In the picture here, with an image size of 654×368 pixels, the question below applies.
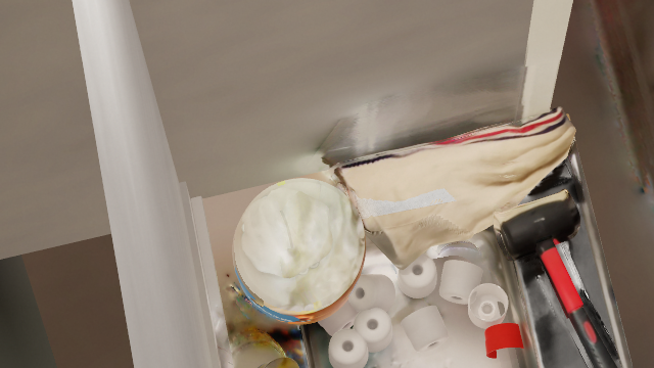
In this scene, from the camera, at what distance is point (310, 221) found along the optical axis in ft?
10.04

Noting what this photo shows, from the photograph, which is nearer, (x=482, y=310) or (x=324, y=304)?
(x=324, y=304)

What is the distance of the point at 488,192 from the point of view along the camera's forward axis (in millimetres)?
3155

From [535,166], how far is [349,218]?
30.4 cm

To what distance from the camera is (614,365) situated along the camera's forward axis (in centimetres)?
306.5

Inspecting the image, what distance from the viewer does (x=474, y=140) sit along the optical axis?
10.426 ft

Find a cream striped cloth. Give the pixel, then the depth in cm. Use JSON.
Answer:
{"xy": [492, 157], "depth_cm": 317.5}

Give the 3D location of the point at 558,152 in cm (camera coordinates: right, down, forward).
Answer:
(34.8, -4.7, 317.2)

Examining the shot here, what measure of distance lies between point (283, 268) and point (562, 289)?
16.25 inches

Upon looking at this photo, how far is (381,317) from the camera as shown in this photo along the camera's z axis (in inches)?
125.91

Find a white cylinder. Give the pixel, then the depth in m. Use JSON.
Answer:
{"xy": [355, 354], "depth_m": 3.180}

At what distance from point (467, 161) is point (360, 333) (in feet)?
1.01

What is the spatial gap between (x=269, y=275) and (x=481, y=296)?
381mm

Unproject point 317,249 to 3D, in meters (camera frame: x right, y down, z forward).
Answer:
(-0.014, 0.095, 3.045)

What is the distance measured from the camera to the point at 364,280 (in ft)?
10.51

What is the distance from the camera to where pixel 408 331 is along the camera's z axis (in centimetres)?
320.4

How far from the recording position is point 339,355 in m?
3.18

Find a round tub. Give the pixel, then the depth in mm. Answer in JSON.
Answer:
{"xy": [276, 297], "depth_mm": 3024}
